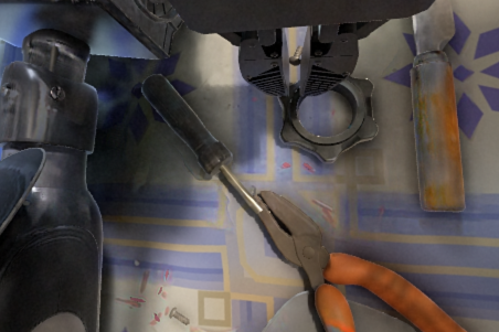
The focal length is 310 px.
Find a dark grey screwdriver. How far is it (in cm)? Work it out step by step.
Location: (213, 162)
Opposite edges: (147, 77), (259, 211)
Size in the image = sqrt((259 - 147)^2 + (211 - 77)^2) = 175 px
Real size: about 13.2 cm
Depth = focal length * real size / size in the image = 310 * 13.2 / 175 = 23.4 cm
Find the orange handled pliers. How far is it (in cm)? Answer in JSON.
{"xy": [401, 297], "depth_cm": 18.3}
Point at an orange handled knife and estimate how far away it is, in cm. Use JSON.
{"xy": [439, 161], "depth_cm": 18.9}
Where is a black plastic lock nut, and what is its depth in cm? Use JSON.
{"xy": [339, 143], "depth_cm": 21.3}
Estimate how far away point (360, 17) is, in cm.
9.8
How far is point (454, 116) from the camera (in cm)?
19.2
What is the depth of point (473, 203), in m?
0.198
